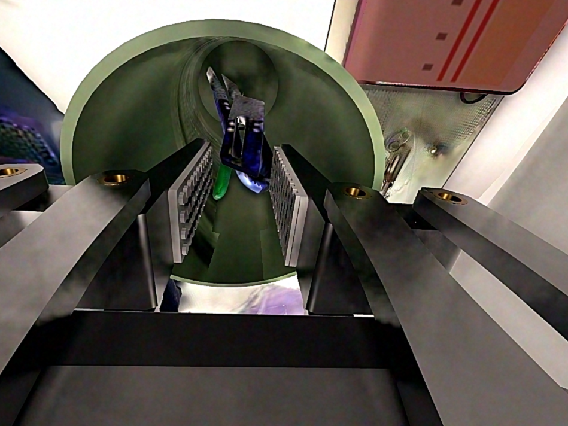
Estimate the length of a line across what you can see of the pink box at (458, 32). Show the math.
Physical size ≈ 16.6 cm
Endpoints: (353, 20), (553, 43)
Apparent size = √((553 - 353)² + (43 - 20)²) = 201 px
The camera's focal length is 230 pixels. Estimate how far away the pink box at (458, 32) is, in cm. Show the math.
Distance from the camera = focal length × physical size / apparent size = 230 × 16.6 / 201 = 19.0 cm
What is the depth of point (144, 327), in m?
0.022
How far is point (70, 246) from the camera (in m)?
0.025
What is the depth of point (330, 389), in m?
0.019
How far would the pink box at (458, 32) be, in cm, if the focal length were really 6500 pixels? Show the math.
Distance from the camera = focal length × physical size / apparent size = 6500 × 16.6 / 201 = 536.8 cm
